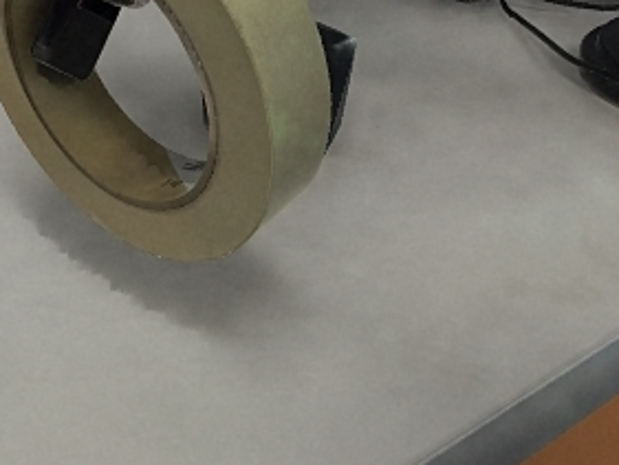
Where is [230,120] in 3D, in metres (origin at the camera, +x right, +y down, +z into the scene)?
(-0.019, -0.027, 0.220)

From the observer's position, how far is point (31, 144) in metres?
0.284

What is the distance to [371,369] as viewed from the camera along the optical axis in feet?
0.977

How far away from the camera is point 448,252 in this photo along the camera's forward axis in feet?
1.178

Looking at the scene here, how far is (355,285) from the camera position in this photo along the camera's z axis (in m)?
0.334

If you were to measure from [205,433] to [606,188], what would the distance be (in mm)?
230

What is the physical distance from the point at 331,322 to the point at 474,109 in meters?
0.200

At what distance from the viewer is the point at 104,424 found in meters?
0.265

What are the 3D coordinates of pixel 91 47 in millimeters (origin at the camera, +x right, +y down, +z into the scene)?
(-67, -56, 274)

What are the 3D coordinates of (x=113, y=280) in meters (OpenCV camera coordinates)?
(-0.068, 0.017, 0.321)

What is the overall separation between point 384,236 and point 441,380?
3.15 inches

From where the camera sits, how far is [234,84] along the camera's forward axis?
0.697 ft

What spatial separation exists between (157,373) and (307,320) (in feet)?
0.184

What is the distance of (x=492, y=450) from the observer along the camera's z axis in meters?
0.295

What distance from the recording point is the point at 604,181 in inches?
16.56

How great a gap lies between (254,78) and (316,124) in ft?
0.089

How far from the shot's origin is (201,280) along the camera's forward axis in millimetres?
327
